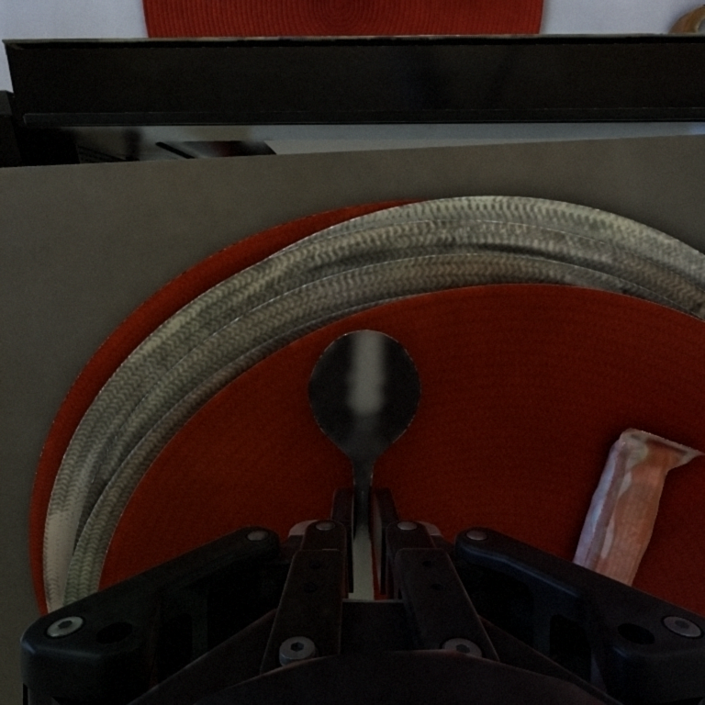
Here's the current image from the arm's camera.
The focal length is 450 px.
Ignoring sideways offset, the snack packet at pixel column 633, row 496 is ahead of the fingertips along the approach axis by 1.5 centimeters.
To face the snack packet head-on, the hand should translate 11.3 centimeters to the right and 0.1 centimeters up.
